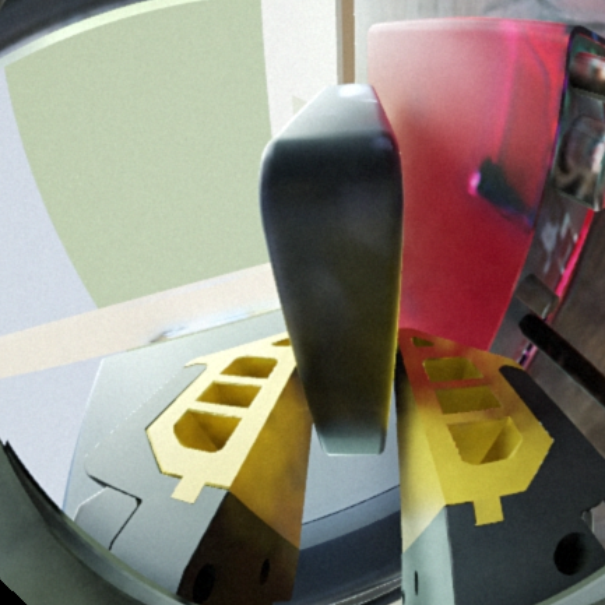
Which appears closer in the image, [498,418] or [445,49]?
[498,418]

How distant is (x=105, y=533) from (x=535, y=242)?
11.5 cm

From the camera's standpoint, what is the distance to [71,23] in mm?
44

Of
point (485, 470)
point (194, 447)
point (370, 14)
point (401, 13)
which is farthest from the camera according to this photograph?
point (370, 14)

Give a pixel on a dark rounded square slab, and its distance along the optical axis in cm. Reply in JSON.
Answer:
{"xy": [345, 207], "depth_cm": 4.1}

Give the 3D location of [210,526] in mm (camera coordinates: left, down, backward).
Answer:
(12, 28, -33)

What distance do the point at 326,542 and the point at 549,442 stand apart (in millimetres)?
119

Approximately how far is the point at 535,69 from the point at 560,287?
92 mm

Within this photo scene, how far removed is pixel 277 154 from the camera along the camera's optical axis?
0.04m

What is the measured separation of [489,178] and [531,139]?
0.066 feet

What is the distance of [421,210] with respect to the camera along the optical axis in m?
0.12

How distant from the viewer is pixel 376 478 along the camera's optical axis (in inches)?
5.53

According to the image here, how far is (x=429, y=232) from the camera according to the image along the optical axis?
0.12 meters

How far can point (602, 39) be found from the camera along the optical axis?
1.39 inches

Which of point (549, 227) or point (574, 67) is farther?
point (549, 227)

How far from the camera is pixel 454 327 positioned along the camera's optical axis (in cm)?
12.2

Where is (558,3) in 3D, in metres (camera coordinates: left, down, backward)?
(-0.087, -0.100, -0.051)

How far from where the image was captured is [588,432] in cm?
10.4
